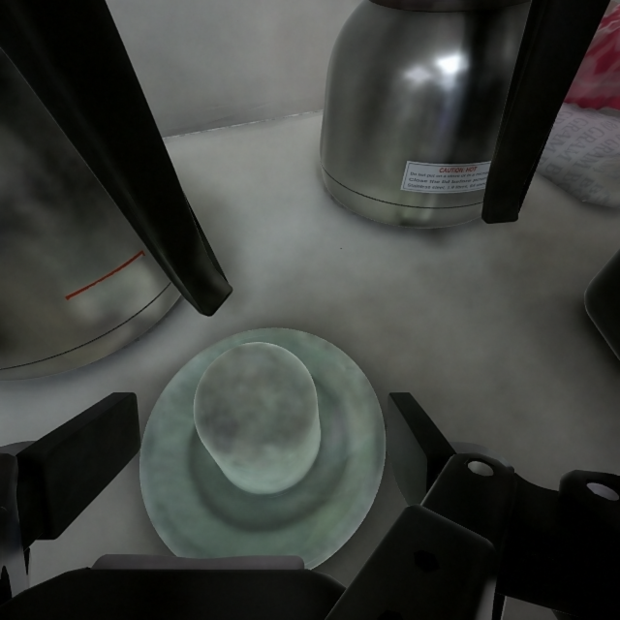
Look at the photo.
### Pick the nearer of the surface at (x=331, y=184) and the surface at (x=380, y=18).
the surface at (x=380, y=18)

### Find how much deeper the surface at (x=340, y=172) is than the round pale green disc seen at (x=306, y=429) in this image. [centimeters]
13.7 cm

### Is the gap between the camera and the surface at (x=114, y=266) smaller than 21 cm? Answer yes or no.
yes

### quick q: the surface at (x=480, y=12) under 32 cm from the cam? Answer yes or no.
yes

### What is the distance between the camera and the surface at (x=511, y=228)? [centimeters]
24.7 cm

